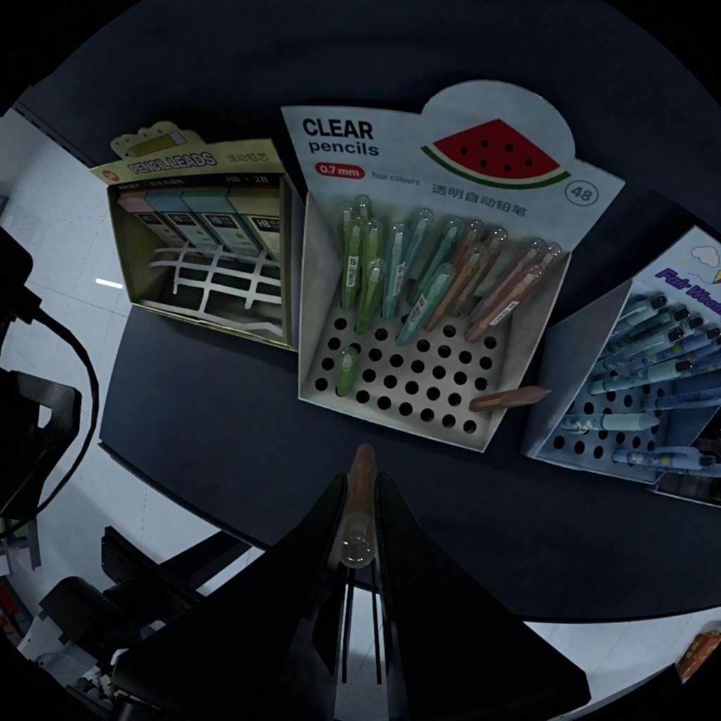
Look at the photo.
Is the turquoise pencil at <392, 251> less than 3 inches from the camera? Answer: no
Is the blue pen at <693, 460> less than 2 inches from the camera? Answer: no
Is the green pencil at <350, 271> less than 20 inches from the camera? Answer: yes
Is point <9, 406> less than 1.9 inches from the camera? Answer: no
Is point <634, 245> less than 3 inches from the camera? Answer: no
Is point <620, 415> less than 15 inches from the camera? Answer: yes
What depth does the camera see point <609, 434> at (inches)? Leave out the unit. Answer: 8.6
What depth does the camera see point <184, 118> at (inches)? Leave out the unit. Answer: 6.0
